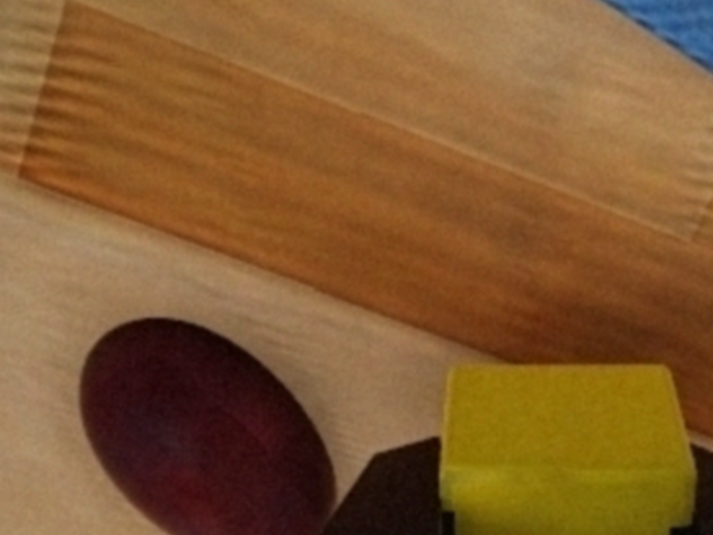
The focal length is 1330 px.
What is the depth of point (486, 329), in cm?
21.2
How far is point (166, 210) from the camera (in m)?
0.203
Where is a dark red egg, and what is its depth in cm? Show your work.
Position in the image: (174, 396)
Opposite edges: (137, 511), (273, 375)
Size in pixels = sqrt((273 - 137)^2 + (511 - 375)^2) = 192 px
True size: about 3.0 cm
Distance = focal length * true size / size in pixels = 1330 * 3.0 / 192 = 20.8 cm
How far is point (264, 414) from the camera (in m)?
0.209
